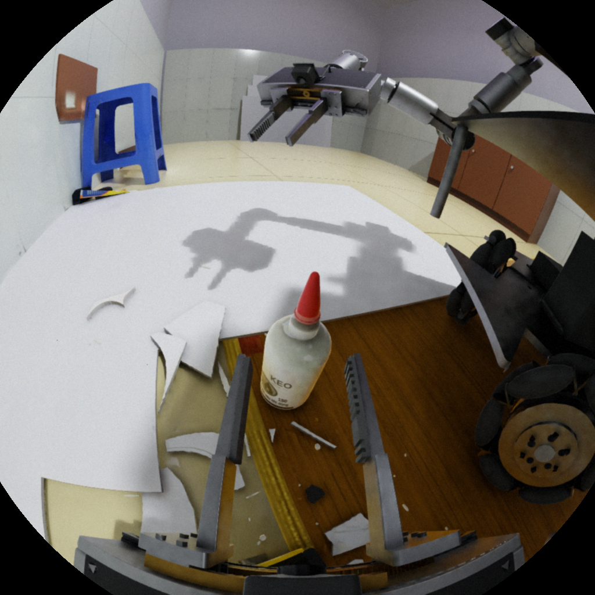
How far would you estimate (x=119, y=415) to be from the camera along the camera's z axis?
177 millimetres

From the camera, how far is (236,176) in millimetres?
932

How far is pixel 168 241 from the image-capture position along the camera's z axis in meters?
0.444

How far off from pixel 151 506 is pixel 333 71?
0.538m

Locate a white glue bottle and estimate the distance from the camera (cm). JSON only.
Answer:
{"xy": [280, 366], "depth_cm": 17.2}

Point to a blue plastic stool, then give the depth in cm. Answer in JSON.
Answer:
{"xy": [107, 104], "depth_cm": 63.6}

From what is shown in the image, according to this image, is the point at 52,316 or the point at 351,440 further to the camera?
the point at 52,316

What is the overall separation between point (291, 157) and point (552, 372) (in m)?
1.864

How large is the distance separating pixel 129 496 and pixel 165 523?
0.043m

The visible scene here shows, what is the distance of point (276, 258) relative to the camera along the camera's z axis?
1.416 feet

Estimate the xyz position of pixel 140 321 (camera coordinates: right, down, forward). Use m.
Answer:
(-0.212, 0.032, 0.276)

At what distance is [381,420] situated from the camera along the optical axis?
0.226m

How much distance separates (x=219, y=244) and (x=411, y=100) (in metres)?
0.479

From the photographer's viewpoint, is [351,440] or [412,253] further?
[412,253]

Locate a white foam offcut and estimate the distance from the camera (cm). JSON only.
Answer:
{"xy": [200, 356], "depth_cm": 24.8}

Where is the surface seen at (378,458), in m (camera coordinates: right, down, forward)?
(0.031, 0.062, 0.075)

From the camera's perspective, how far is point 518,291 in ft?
0.688

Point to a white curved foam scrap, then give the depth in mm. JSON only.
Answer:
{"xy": [188, 444], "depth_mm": 179}

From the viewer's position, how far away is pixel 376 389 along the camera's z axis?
0.257 meters

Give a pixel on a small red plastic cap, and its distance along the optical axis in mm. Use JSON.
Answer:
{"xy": [308, 298], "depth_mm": 150}

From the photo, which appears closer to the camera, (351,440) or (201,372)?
(351,440)

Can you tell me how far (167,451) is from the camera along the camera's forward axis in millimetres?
172
